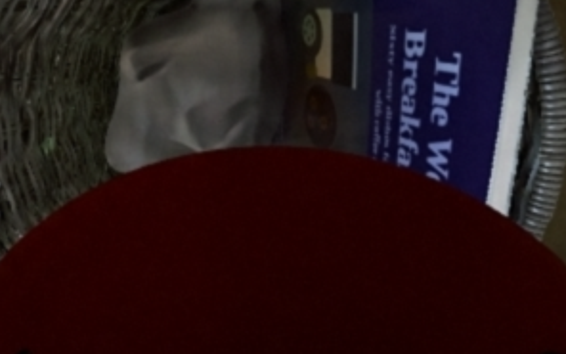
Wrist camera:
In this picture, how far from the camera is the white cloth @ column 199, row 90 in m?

0.301 m

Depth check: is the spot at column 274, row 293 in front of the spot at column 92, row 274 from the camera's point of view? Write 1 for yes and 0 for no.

0

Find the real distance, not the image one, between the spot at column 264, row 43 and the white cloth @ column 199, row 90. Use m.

0.058 m

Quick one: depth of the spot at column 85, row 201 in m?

0.072 m

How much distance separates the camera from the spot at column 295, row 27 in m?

0.301 m

